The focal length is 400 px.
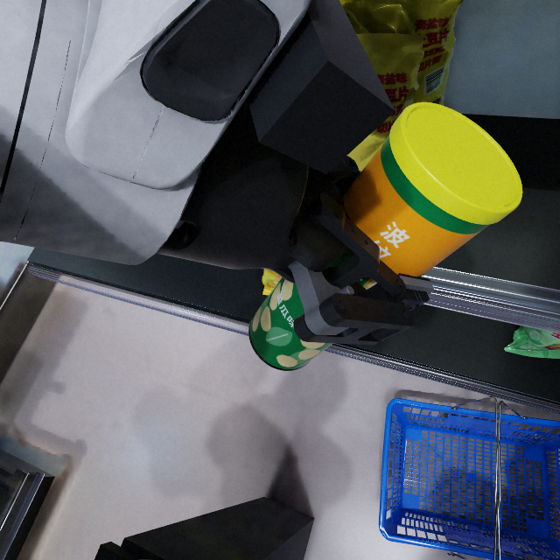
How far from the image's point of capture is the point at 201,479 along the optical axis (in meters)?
1.106

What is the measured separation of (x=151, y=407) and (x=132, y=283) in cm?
38.7

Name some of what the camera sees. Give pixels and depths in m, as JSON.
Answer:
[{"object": "blue shopping basket", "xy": [535, 526], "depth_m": 0.886}]

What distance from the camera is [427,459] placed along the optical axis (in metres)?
0.988

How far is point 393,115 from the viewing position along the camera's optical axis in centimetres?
46.0

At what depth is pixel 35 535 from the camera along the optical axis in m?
1.152

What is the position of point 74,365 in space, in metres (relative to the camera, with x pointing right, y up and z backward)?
(-0.702, -0.292, -1.356)

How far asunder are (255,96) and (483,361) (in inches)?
36.08

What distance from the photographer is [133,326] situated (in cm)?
136.2

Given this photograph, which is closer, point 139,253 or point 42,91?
point 42,91

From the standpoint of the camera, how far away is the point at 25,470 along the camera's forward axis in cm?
104.2

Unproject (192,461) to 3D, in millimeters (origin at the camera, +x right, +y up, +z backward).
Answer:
(-248, -518, -1131)

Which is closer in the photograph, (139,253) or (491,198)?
(139,253)

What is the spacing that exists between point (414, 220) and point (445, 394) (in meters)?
0.993

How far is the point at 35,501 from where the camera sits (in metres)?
1.160

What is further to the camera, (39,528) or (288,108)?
(39,528)

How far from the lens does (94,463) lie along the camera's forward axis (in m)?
1.199

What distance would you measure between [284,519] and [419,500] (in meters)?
0.336
